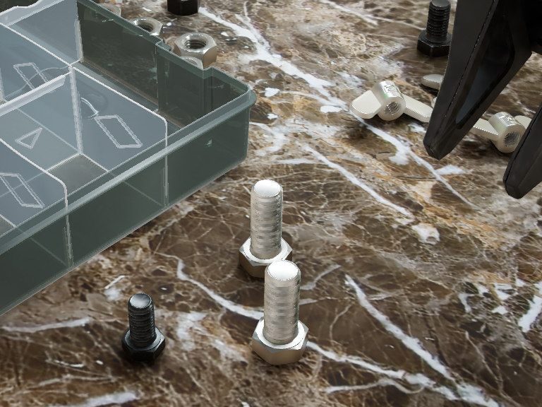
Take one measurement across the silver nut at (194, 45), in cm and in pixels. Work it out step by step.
True size ≈ 2.7 cm
Endpoints: (178, 38), (216, 55)
Apparent size = sqrt((216 - 178)^2 + (55 - 38)^2) = 42 px
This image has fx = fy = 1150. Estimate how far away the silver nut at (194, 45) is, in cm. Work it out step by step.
Depth = focal length * true size / apparent size = 1150 * 2.7 / 42 = 73.9 cm
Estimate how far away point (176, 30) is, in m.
0.755
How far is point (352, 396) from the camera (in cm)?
52.0
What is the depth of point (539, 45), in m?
0.504
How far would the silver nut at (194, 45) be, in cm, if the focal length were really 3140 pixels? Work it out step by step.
Depth = focal length * true size / apparent size = 3140 * 2.7 / 42 = 201.9 cm
